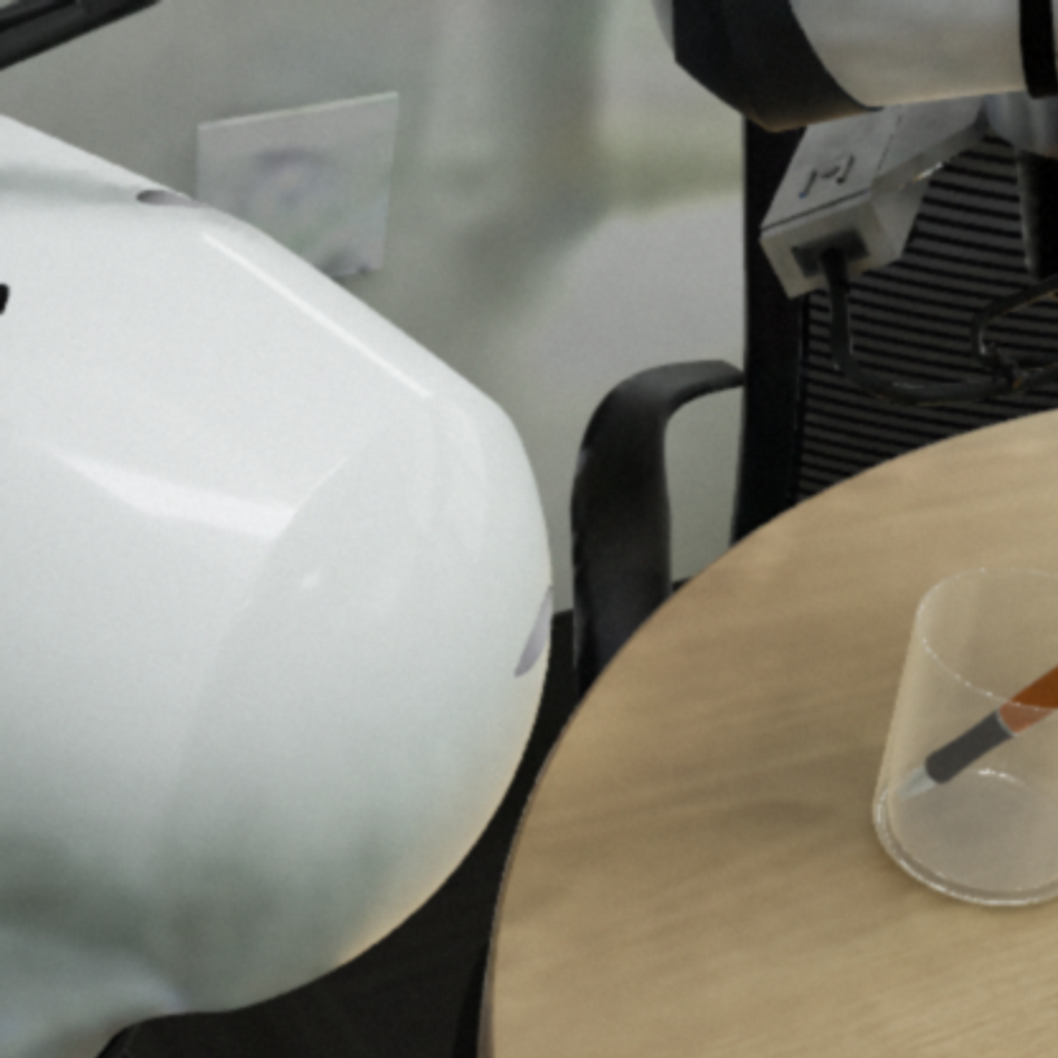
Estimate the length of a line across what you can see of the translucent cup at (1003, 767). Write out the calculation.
True size ≈ 11.8 cm
Edges: (973, 902), (1048, 573)
Size in the image = √((1048 - 973)² + (902 - 573)²) = 337 px
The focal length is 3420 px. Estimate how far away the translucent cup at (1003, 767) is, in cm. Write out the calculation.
Distance = focal length · true size / size in the image = 3420 · 11.8 / 337 = 119.8 cm
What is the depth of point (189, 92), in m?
1.92
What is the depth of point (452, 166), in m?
2.06
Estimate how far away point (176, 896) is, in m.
0.44
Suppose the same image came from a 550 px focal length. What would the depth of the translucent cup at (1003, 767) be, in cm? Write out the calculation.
Distance = focal length · true size / size in the image = 550 · 11.8 / 337 = 19.3 cm
